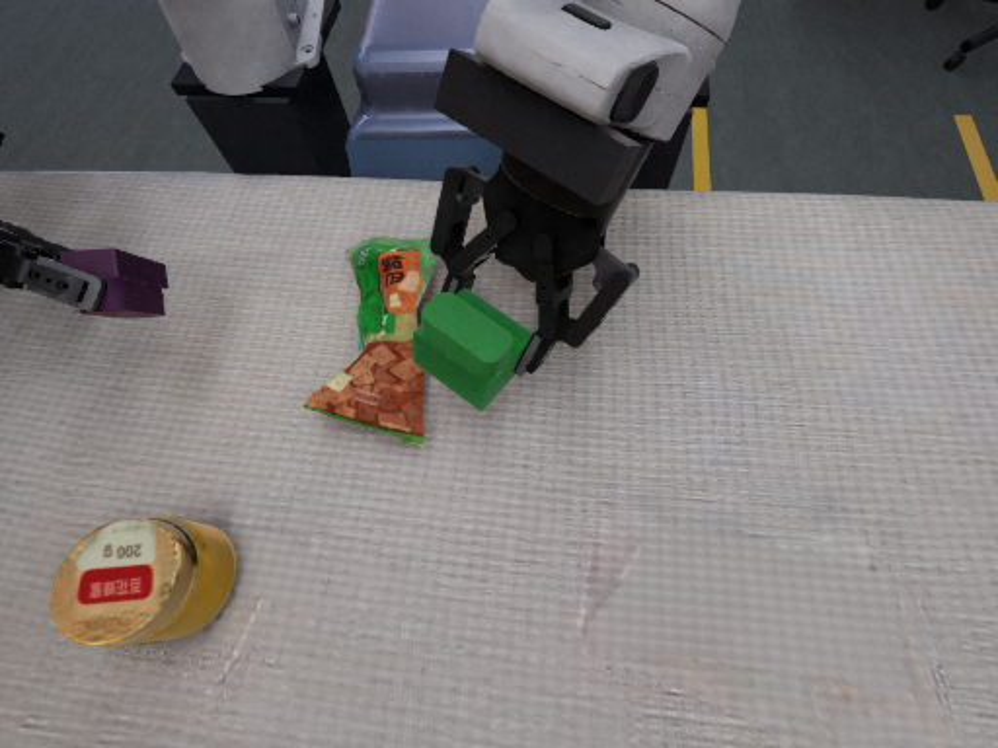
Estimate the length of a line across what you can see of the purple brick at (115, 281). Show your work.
True size ≈ 4.6 cm
Edges: (115, 247), (115, 317)
Size in pixels = 317 − 247 = 70 px
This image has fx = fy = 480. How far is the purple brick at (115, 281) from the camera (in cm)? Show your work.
Distance from the camera = focal length × true size / size in pixels = 480 × 4.6 / 70 = 31.5 cm
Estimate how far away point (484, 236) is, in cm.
30.3
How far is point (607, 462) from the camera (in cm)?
38.8
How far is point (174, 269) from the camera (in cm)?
49.7
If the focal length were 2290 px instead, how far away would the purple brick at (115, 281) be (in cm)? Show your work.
Distance from the camera = focal length × true size / size in pixels = 2290 × 4.6 / 70 = 150.5 cm
